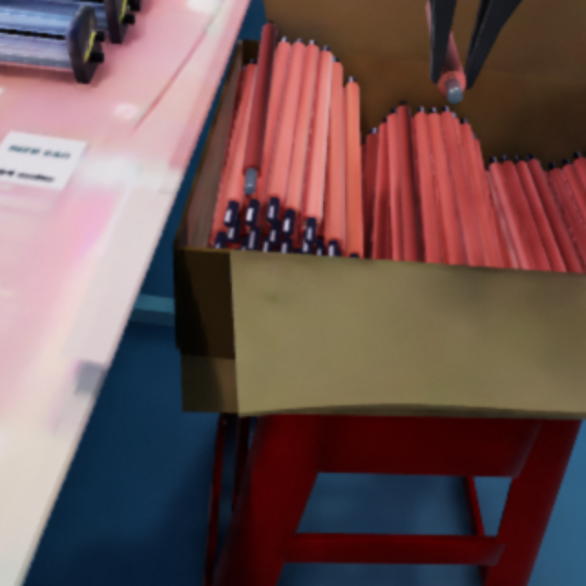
How much distance lies between the stool at (252, 526) and the point at (406, 460), point to point? Report lengths in mm. -> around 176 millimetres
How much distance lies between the point at (303, 41) and the point at (338, 194), point to point? Report lengths in mm. -> around 219 millimetres
How much distance lies between the point at (462, 329) and the point at (157, 535), point to point? Report lengths in mm. -> around 763 millimetres
How much distance lies between the point at (382, 367) and the point at (398, 439), point to point? Report lengths in mm. -> around 251 millimetres
Which of the two, the point at (157, 535) or the stool at (252, 526), is further from the camera? -> the point at (157, 535)
depth of the point at (338, 194)
Report lengths in mm. -> around 530 millimetres
depth of the point at (462, 329)
Report lengths in mm. -> around 433 millimetres
